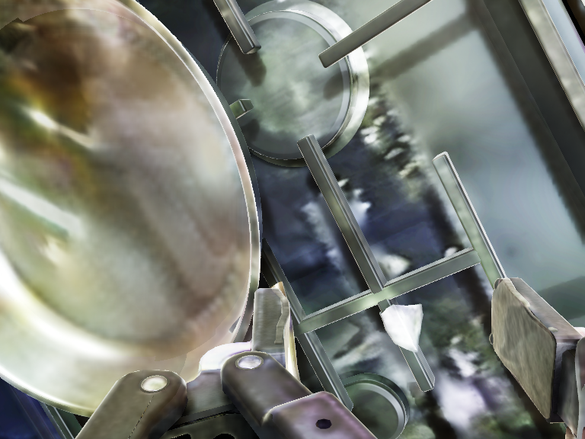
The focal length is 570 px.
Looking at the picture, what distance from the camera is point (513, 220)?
331 mm

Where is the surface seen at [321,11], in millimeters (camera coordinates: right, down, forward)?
(17, -122, 337)

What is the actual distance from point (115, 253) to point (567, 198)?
0.919 feet

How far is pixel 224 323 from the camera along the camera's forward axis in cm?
35.1

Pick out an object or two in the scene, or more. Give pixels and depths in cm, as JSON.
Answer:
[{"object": "stove grate", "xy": [474, 256], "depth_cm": 29.5}]

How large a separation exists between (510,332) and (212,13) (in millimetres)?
288

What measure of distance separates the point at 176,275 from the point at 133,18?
156 mm

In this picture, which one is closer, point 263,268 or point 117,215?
point 263,268

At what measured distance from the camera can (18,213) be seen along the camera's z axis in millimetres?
405

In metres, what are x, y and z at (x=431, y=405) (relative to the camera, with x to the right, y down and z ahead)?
(0.093, 0.125, 0.384)

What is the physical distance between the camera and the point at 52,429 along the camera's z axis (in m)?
0.481

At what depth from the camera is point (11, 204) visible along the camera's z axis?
0.405m

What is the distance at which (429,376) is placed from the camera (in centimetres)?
32.7

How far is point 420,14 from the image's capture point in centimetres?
31.8

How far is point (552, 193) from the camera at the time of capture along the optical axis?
319 mm

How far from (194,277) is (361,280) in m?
0.108

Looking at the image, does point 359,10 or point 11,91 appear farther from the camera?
point 11,91

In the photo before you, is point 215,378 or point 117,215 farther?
point 117,215
